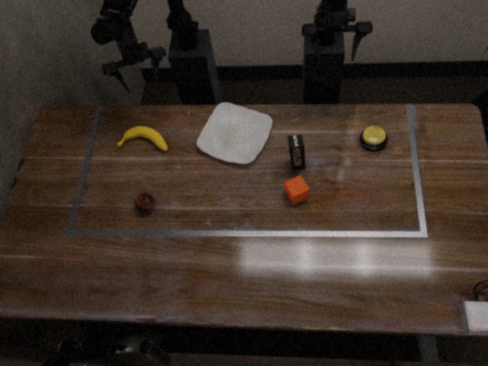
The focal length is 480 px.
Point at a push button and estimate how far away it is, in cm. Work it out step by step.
Location: (374, 135)
Edge pixels: (359, 138), (387, 138)
Size in pixels = 387 - 359 = 28 px
Actual size ≈ 8.3 cm
Depth = focal length · actual size / size in pixels = 480 · 8.3 / 28 = 142.3 cm
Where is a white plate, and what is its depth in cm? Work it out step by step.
Location: (228, 144)
Edge pixels: (205, 124), (264, 144)
Size in pixels = √((264 - 205)² + (144 - 124)²) = 62 px
Actual size ≈ 20.9 cm
Depth = focal length · actual size / size in pixels = 480 · 20.9 / 62 = 161.8 cm
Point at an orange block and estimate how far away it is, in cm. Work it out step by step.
Location: (291, 186)
Edge pixels: (291, 179), (302, 201)
Size in pixels = √((302 - 291)² + (201 - 179)²) = 25 px
Actual size ≈ 7.6 cm
Depth = focal length · actual size / size in pixels = 480 · 7.6 / 25 = 145.9 cm
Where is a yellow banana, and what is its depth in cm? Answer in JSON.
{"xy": [142, 133], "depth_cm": 156.6}
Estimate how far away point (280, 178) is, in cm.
147.3
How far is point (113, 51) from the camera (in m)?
2.382
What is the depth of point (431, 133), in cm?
150.9
